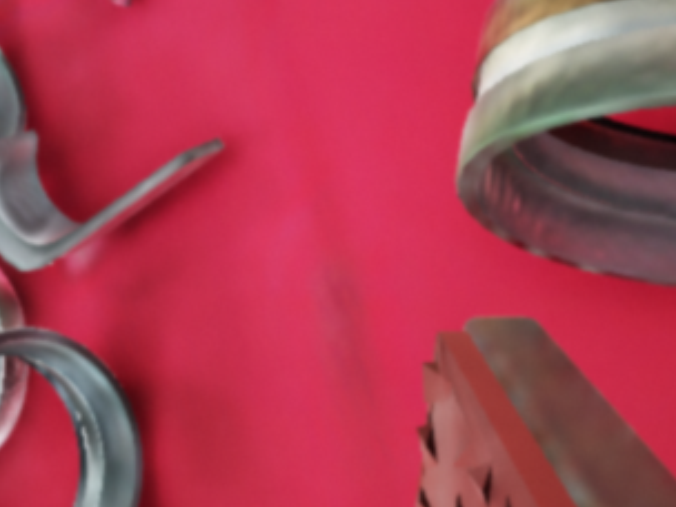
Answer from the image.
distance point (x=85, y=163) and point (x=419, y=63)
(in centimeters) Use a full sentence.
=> The estimated distance from point (x=419, y=63) to point (x=85, y=163) is 11 centimeters.
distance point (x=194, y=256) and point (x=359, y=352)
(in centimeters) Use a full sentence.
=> The estimated distance from point (x=359, y=352) to point (x=194, y=256) is 6 centimeters.
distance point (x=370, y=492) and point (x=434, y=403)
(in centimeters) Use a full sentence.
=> The estimated distance from point (x=434, y=403) to point (x=370, y=492) is 15 centimeters.
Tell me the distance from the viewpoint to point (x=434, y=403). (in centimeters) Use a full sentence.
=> The range from the camera to point (x=434, y=403) is 7 centimeters.
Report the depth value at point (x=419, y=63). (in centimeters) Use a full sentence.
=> The distance from the camera to point (x=419, y=63) is 22 centimeters.
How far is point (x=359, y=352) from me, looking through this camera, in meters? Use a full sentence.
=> The z-distance from the camera to point (x=359, y=352) is 0.22 meters.
